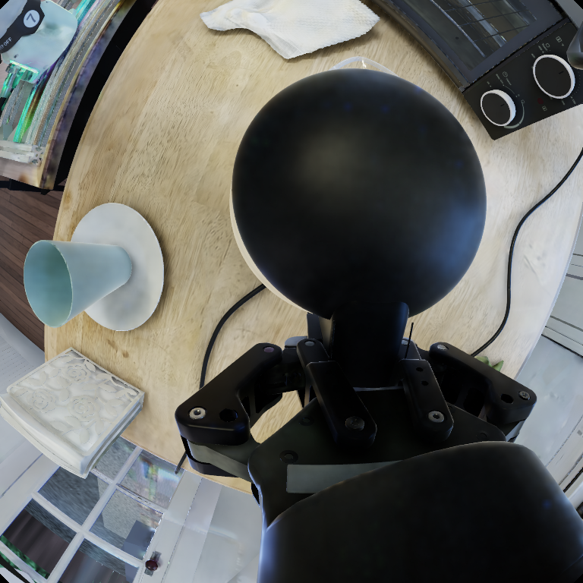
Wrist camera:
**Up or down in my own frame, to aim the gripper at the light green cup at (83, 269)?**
Up.

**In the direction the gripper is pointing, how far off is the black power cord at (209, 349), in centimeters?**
14.3 cm.

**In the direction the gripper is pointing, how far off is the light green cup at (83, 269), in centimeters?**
5.5 cm.

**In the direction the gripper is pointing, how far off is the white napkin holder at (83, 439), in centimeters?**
1.1 cm.

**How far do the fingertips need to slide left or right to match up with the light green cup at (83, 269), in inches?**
9.2 in to the left.

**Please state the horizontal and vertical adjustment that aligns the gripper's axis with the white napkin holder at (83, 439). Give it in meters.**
0.280 m to the left; 0.166 m down.

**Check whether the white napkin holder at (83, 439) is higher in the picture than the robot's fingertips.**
No.

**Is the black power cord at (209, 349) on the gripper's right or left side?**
Left.

